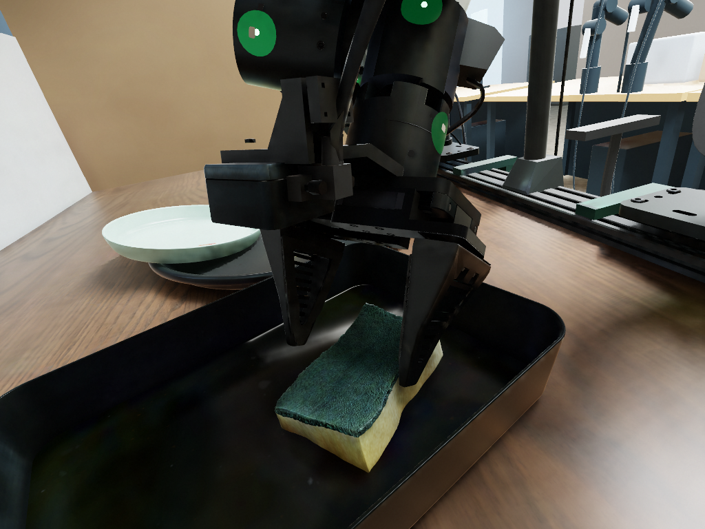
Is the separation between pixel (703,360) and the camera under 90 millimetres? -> no
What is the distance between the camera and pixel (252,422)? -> 204 millimetres
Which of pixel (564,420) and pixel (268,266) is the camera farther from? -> pixel (268,266)
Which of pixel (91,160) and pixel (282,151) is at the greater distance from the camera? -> pixel (91,160)
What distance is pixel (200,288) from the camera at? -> 381 millimetres
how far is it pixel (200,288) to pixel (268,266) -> 73 millimetres
